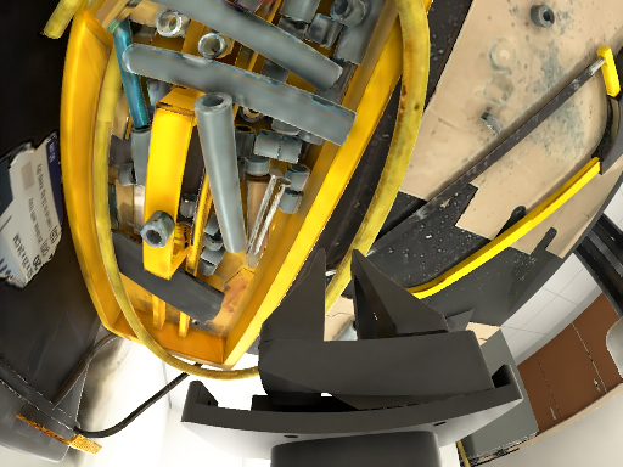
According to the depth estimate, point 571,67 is 13.9 cm from the camera.
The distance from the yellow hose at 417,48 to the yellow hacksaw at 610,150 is 26.2 cm.
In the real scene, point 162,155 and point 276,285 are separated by 13.6 cm, point to point.
